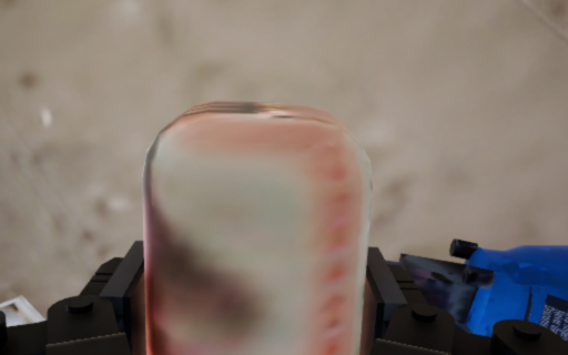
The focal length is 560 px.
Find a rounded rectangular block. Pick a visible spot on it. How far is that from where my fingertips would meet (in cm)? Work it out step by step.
Where the fingertips would meet: pixel (256, 282), depth ~ 15.3 cm
Rounded rectangular block: pixel (239, 200), depth ~ 11.3 cm
Forward = object depth - fingertip depth = 11.3 - 15.3 = -4.0 cm
Right of the fingertips ~ -0.2 cm
Down from the fingertips ~ -2.4 cm
Total distance = sqrt(forward**2 + right**2 + down**2) = sqrt((-4.0)**2 + (-0.2)**2 + (-2.4)**2) = 4.7 cm
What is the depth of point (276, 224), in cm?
11.5
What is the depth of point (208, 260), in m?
0.116
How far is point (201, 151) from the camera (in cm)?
11.3
